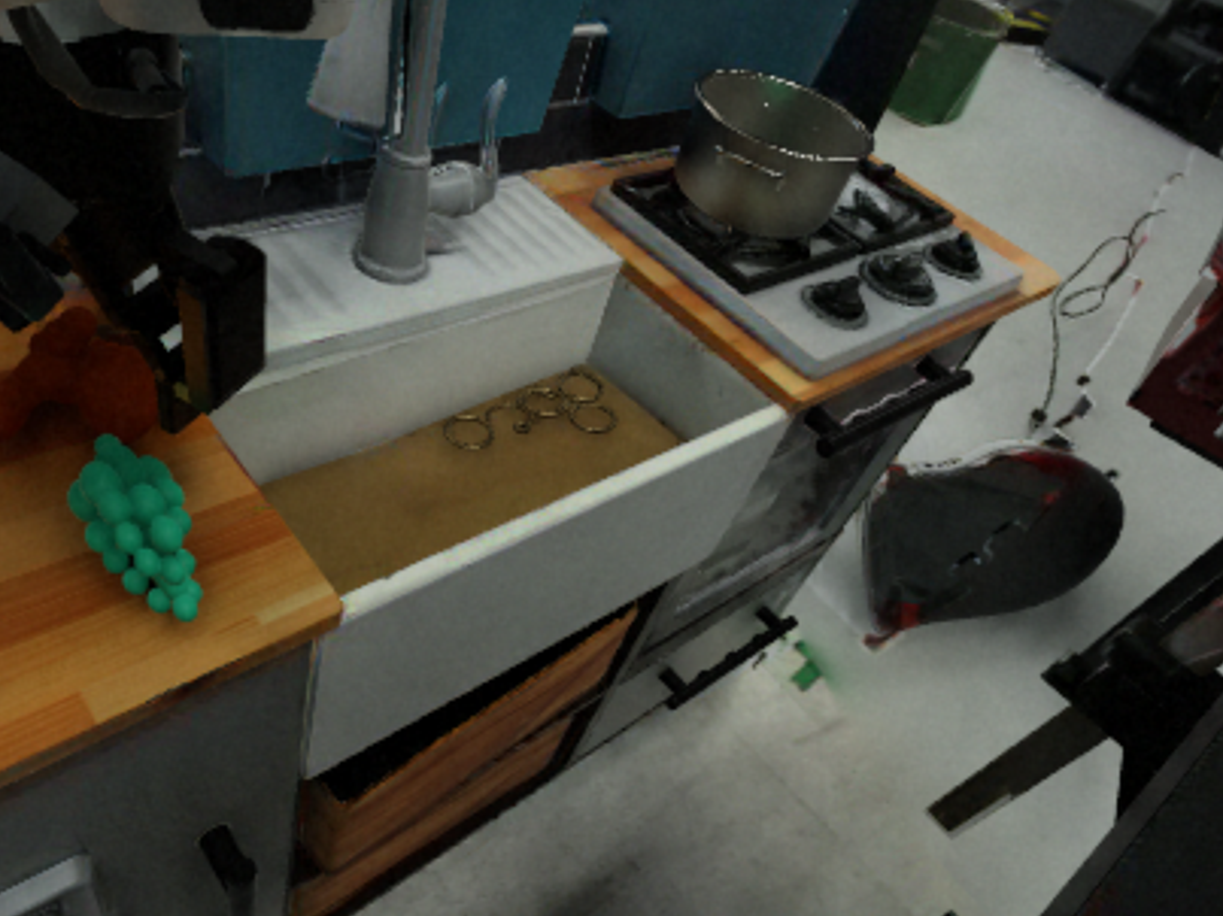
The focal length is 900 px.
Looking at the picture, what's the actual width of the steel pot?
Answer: Approx. 111mm.
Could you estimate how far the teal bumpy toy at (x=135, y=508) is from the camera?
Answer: Approx. 349mm.
